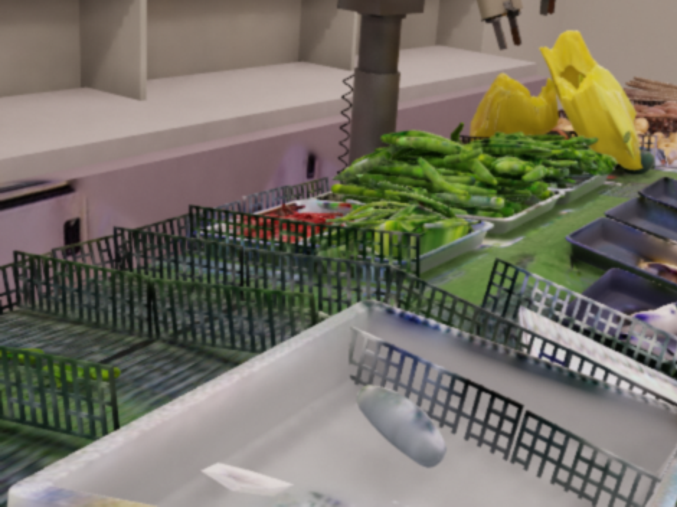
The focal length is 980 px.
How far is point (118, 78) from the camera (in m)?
3.77
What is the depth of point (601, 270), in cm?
218.5
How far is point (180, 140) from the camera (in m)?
3.42
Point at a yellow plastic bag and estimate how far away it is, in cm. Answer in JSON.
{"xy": [610, 115], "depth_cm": 293.8}
